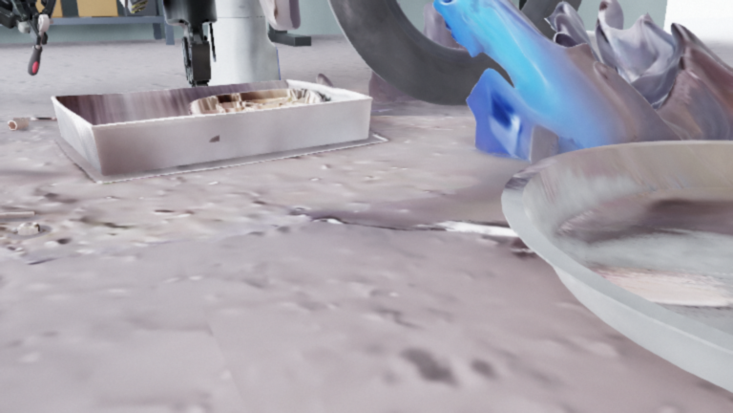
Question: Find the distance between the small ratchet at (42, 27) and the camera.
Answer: 40.4 inches

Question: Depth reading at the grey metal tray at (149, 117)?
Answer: 35.1 inches

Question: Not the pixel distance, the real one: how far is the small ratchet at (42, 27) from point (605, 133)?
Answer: 34.8 inches

